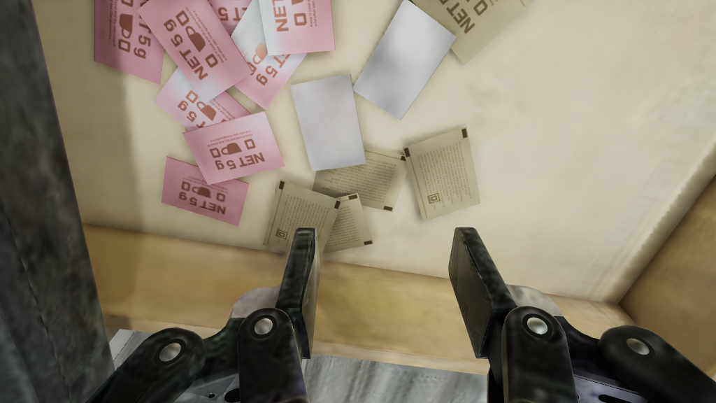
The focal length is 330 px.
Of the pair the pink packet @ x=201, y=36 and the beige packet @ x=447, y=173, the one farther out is the beige packet.
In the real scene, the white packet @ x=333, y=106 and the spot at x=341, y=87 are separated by 0.013 meters, point to point.
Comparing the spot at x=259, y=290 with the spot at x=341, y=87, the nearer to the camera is the spot at x=259, y=290.
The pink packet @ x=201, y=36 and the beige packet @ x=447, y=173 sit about 0.176 meters from each other.
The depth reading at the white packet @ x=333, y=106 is 0.212 meters.
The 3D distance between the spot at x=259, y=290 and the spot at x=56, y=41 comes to 0.222 meters.
